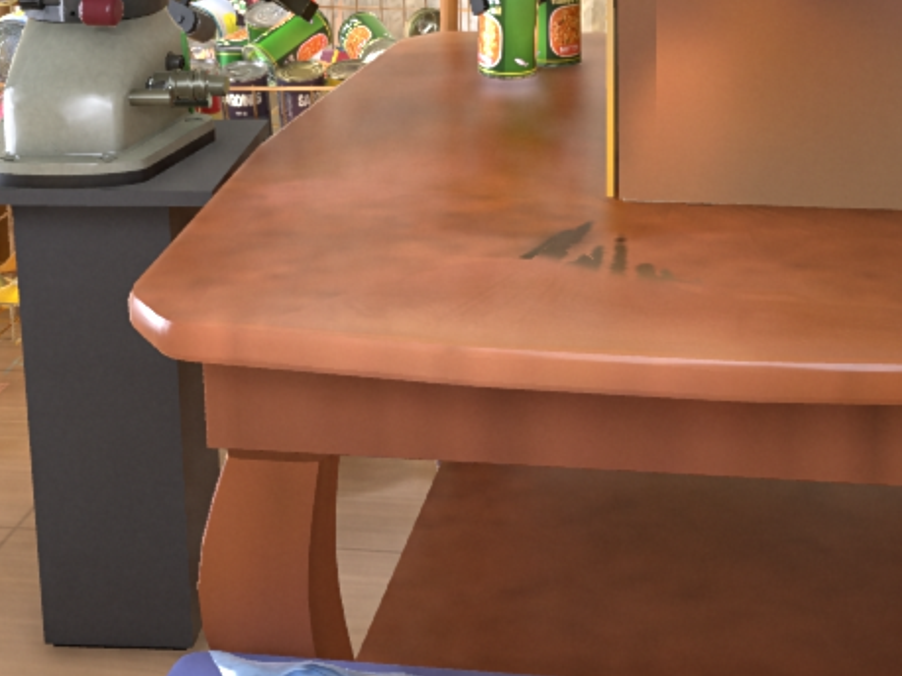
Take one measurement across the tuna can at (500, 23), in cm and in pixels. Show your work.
True size ≈ 5.1 cm
Endpoints: (479, 23), (538, 25)
Size in the image = √((538 − 479)² + (25 − 23)²) = 59 px
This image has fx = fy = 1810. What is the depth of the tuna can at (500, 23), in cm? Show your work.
Distance = focal length × true size / size in the image = 1810 × 5.1 / 59 = 156.5 cm
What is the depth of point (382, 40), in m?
1.943
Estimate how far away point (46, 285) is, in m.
1.487
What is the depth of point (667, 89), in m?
1.205
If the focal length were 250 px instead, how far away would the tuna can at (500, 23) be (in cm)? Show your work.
Distance = focal length × true size / size in the image = 250 × 5.1 / 59 = 21.6 cm
